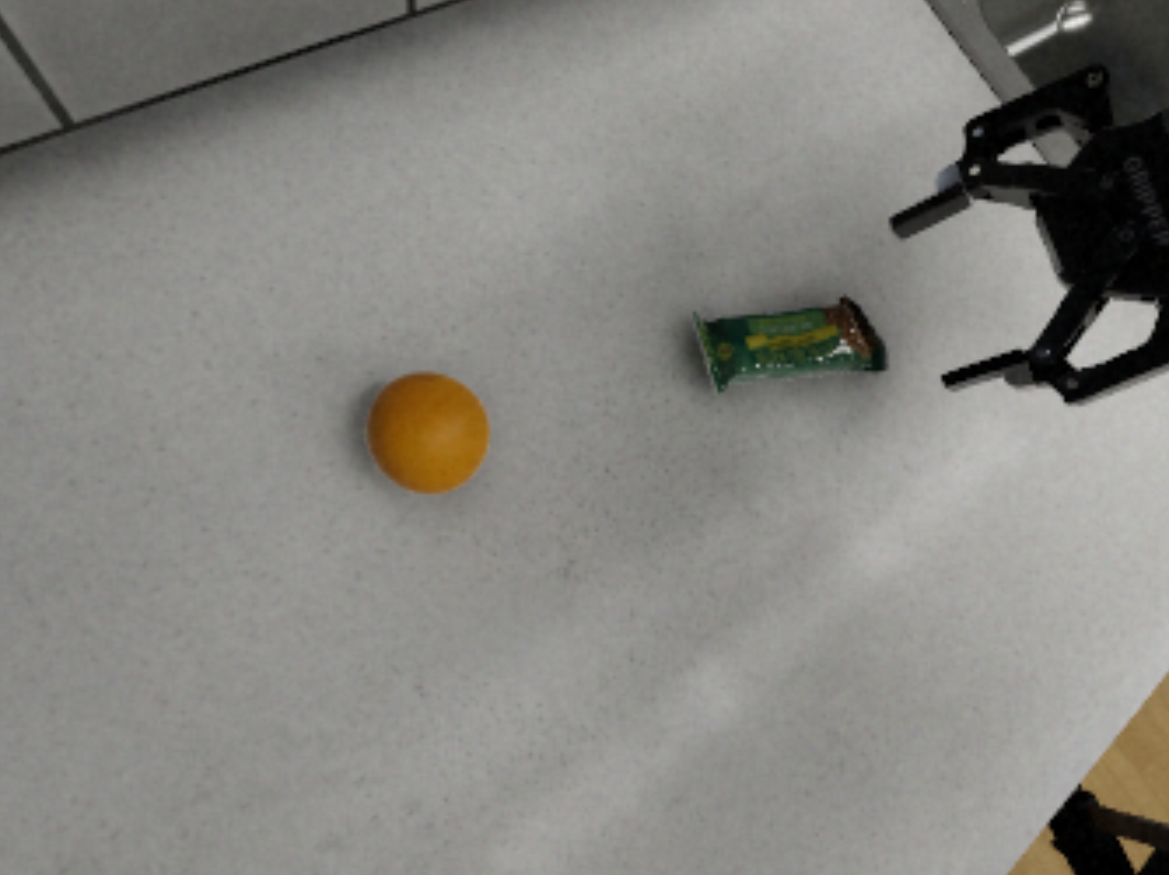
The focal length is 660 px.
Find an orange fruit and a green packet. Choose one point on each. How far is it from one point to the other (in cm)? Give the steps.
Orange fruit: pixel (435, 446), depth ~ 30.5 cm
Green packet: pixel (834, 348), depth ~ 41.1 cm
Gap in the image plane ~ 23.0 cm
Depth gap = 41.1 - 30.5 = 10.6 cm
Total distance = sqrt(gap in the image plane**2 + depth gap**2) = sqrt(23.0**2 + 10.6**2) = 25.3 cm
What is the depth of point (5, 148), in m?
0.33
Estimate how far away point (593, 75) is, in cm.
44.0
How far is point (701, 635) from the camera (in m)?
0.37
